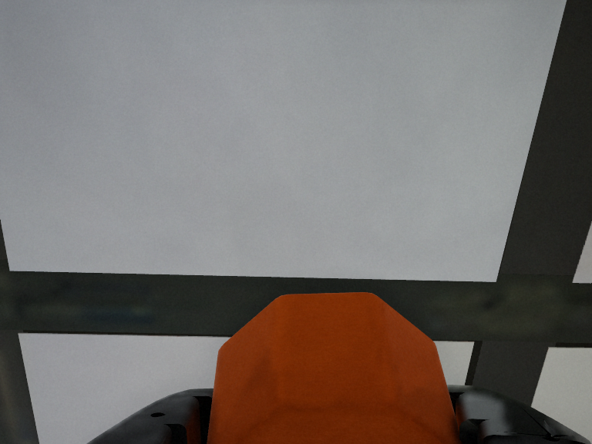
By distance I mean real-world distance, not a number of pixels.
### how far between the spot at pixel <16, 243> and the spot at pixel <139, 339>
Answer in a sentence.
From the spot at pixel <16, 243> to the spot at pixel <139, 339> it is 29 mm.

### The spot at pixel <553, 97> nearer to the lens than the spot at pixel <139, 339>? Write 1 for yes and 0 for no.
1

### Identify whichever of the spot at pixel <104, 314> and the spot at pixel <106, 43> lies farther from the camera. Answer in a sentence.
Between the spot at pixel <106, 43> and the spot at pixel <104, 314>, the one that lies farther from the camera is the spot at pixel <104, 314>.

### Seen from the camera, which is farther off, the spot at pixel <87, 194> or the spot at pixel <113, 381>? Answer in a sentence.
Of the spot at pixel <87, 194> and the spot at pixel <113, 381>, the more remote from the camera is the spot at pixel <113, 381>.

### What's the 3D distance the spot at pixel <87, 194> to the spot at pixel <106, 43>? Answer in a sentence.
The straight-line distance between the spot at pixel <87, 194> and the spot at pixel <106, 43> is 26 mm.

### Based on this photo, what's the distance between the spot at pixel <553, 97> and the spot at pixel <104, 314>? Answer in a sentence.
The spot at pixel <553, 97> and the spot at pixel <104, 314> sit about 86 mm from each other.

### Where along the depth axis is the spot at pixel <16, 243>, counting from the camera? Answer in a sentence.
The estimated depth of the spot at pixel <16, 243> from the camera is 123 mm.

